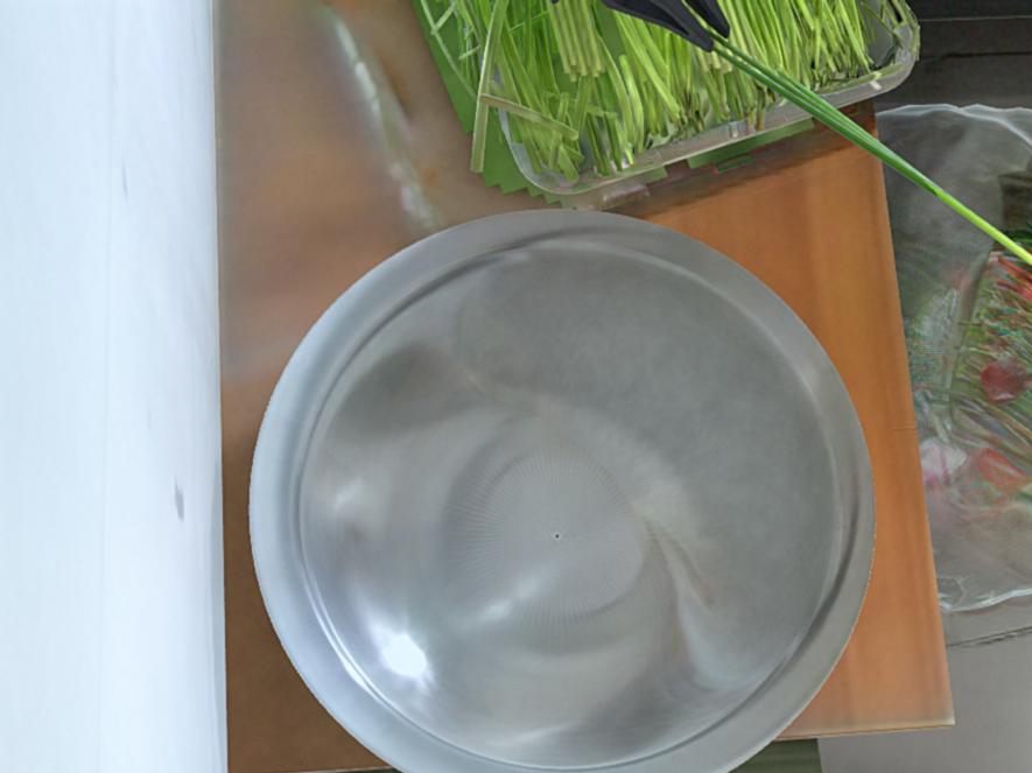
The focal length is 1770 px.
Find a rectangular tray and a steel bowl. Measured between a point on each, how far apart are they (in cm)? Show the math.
Rectangular tray: pixel (655, 159), depth ≈ 109.4 cm
Steel bowl: pixel (406, 535), depth ≈ 106.1 cm
Difference across the image ≈ 27.6 cm
Depth difference = 109.4 − 106.1 = 3.3 cm
Distance = √(difference across the image² + depth difference²) = √(27.6² + 3.3²) = 27.8 cm
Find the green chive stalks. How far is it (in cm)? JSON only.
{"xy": [812, 102], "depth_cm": 94.1}
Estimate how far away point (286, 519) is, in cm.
96.2
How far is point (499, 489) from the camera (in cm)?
107.1
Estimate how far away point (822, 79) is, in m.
1.12
